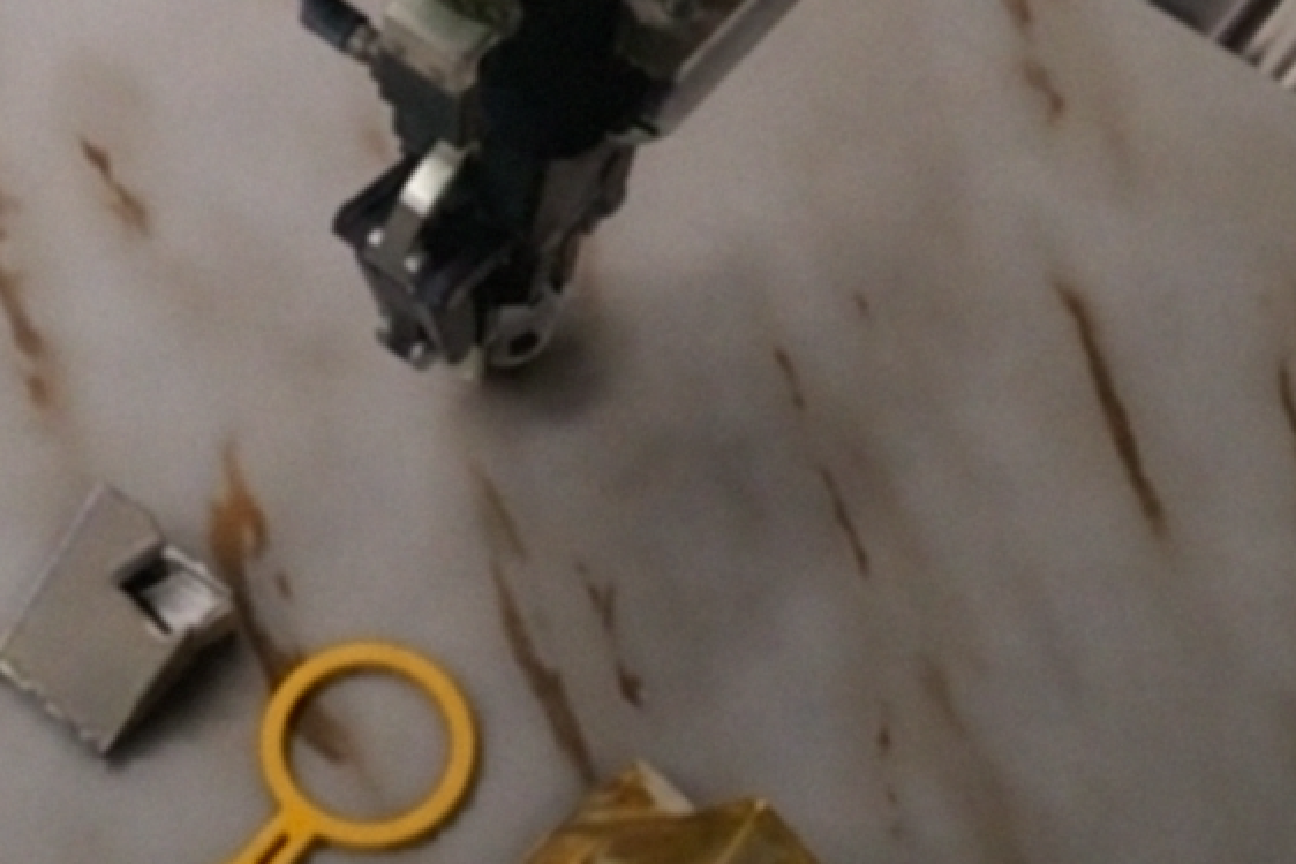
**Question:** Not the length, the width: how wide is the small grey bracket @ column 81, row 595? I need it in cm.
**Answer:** 6.0

